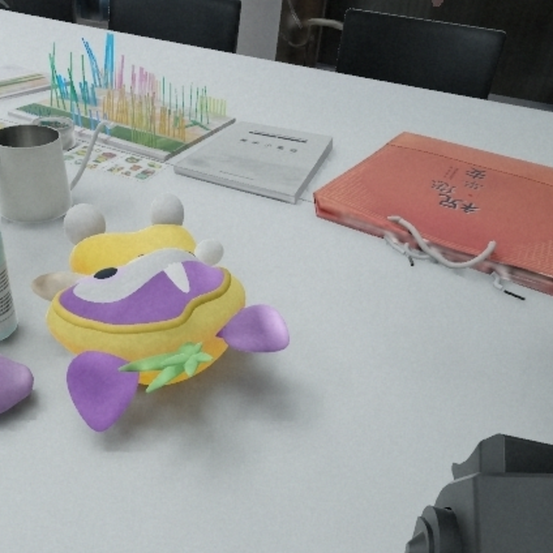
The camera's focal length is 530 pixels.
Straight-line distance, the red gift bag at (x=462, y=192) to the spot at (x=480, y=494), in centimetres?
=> 60.8 centimetres.
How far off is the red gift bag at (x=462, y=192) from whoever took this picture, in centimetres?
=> 73.6 centimetres.
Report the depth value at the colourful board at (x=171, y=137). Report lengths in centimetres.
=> 80.1 centimetres.
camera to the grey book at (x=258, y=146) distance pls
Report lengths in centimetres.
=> 80.3 centimetres.
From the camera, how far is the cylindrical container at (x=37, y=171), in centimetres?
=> 53.6 centimetres.
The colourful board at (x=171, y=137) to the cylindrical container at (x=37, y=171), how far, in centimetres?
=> 29.9 centimetres.
